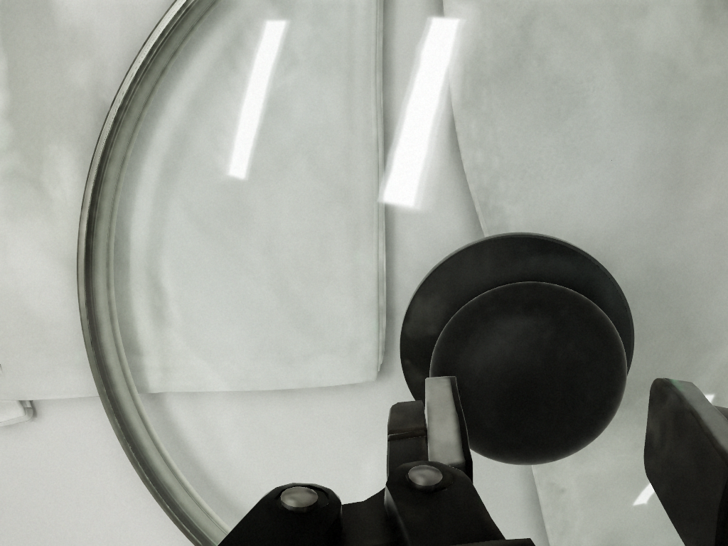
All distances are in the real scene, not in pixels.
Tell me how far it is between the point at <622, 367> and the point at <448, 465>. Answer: about 0.078 m
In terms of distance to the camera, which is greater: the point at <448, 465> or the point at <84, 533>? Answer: the point at <84, 533>
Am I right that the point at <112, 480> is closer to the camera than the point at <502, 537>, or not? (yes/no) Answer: no
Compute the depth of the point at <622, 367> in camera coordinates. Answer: about 0.189 m
